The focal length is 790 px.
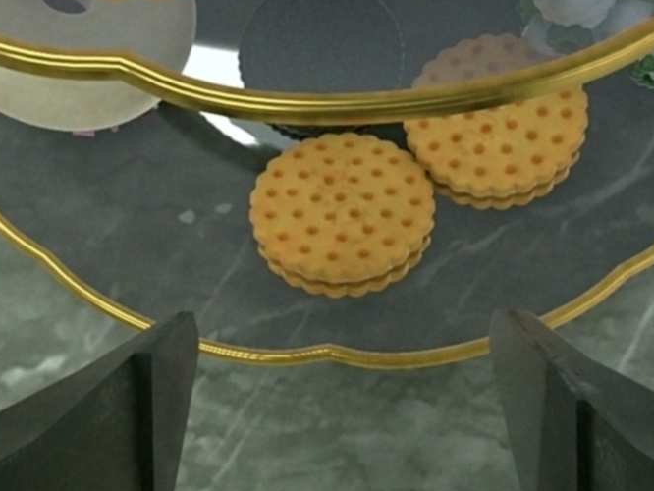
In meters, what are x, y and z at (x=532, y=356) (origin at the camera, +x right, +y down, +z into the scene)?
(0.031, 0.017, 0.119)

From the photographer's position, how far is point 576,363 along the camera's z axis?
0.107m

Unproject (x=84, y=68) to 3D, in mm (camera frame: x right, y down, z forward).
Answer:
(-27, -20, 88)

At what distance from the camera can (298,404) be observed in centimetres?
21.7

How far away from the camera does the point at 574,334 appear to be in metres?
0.218

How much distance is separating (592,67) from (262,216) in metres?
0.123

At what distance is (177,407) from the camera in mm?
139

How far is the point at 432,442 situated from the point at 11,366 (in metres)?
0.120

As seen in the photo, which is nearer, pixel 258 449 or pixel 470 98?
pixel 470 98

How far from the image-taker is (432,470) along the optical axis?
0.212m

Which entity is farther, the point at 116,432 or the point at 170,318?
the point at 170,318

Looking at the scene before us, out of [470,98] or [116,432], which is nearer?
[470,98]

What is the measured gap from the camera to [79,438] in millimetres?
100

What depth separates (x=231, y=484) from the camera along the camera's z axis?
21.3 cm

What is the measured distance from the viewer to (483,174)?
20.1 cm

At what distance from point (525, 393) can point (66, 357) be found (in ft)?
0.470

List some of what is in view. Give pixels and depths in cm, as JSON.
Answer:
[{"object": "orange cookie", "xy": [330, 211], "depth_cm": 20.0}]
